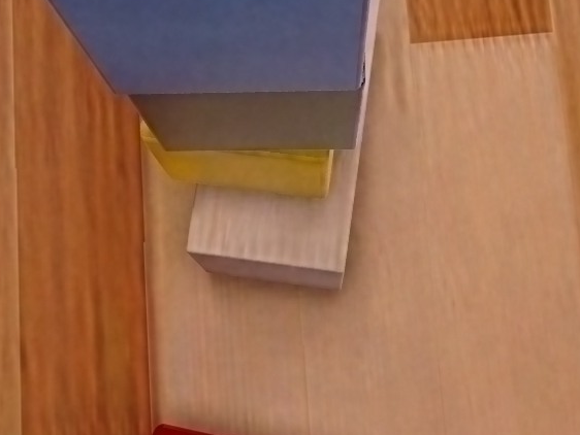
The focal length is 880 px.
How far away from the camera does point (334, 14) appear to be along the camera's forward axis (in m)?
0.082

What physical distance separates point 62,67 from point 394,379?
0.333 feet

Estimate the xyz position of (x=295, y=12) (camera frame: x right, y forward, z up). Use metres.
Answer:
(0.001, 0.082, 0.019)

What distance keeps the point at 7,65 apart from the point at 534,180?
12.0 centimetres

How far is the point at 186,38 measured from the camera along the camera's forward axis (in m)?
0.087

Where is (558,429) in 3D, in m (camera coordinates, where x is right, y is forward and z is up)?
(0.055, 0.180, -0.044)

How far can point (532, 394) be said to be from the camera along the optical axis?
0.594ft

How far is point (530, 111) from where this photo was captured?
19.3cm

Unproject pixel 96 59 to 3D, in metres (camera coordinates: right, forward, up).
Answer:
(-0.020, 0.093, 0.017)

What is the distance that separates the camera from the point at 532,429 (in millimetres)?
180

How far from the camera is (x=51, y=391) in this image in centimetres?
18.5

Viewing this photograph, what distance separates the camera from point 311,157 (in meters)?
0.133

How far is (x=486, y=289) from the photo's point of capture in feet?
0.610

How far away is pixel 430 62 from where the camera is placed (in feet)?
0.643
